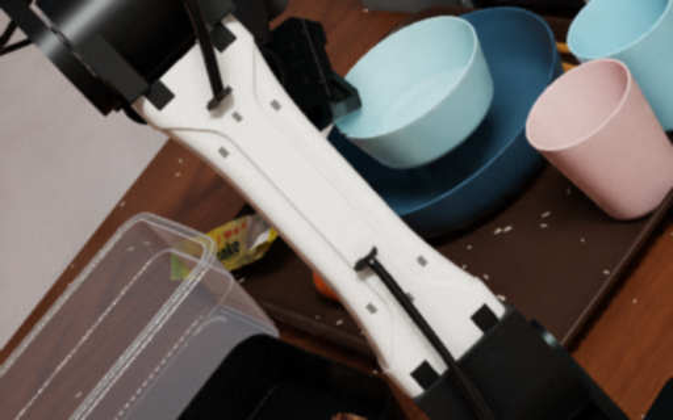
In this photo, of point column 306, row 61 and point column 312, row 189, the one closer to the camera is point column 312, row 189.
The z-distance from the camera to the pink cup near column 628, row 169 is 1.13 meters.
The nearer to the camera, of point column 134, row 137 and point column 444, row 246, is point column 444, row 246.
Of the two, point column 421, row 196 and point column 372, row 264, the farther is point column 421, row 196.
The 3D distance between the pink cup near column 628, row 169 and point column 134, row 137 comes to 0.62 meters.
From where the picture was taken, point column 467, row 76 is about 1.24 meters away.
